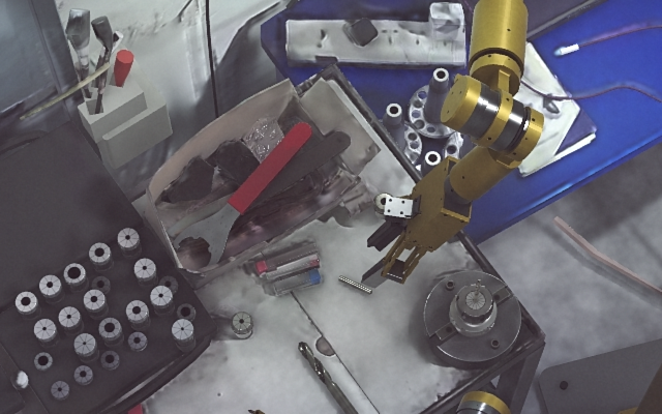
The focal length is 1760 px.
Q1. I'd like the distance from the camera to the dark flat spanner at 281,180. Answer in feet.
A1. approximately 8.0 feet

Q2. How far is the long whitish slab at 422,43 beyond the collet at 158,293 as seen from the camera? Answer in feet.
A2. approximately 1.9 feet

Q3. The tool holder tightening fixture at 483,351 — depth? Answer in feet.
A3. approximately 7.8 feet

